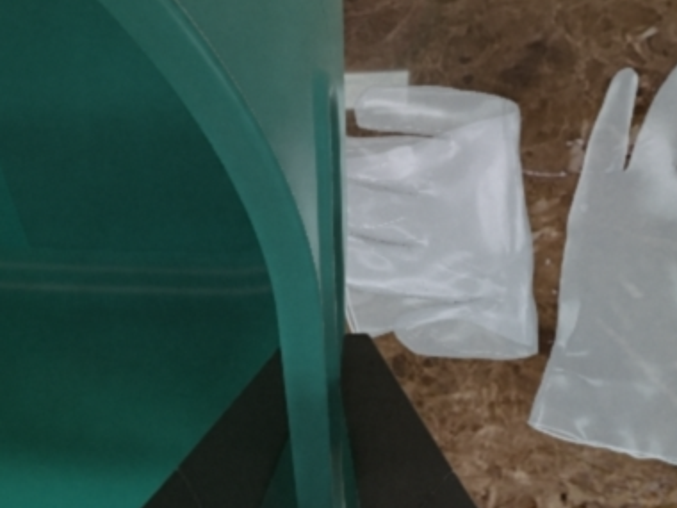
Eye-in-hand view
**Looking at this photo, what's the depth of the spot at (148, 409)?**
19.9 centimeters

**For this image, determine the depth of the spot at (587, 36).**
36.5 centimeters

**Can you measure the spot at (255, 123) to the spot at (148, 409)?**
16.9 centimeters

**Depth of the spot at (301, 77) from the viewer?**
7.5 centimeters

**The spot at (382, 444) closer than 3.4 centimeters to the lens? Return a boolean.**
false

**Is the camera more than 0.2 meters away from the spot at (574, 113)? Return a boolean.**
true

